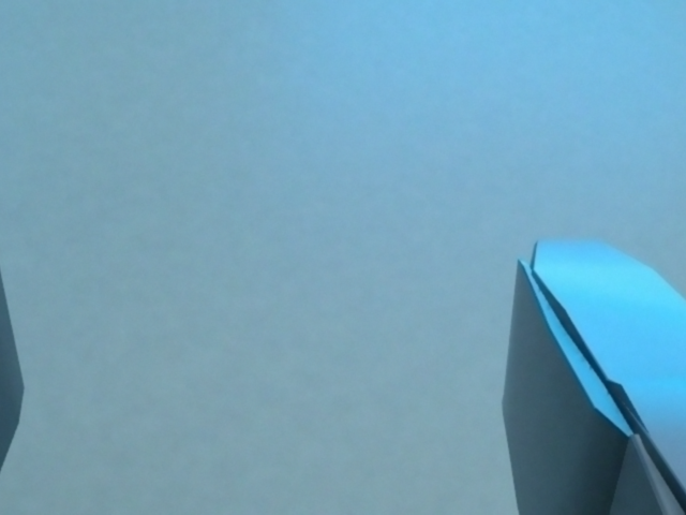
depth to pixel (632,281) = 3.3 in.
pixel (12,398) minus pixel (568,357) depth = 1.0 in.
viewer distance to pixel (567,439) = 2.8 in.
pixel (561,364) depth value = 2.8 in.
pixel (658,320) camera range = 2.9 in.
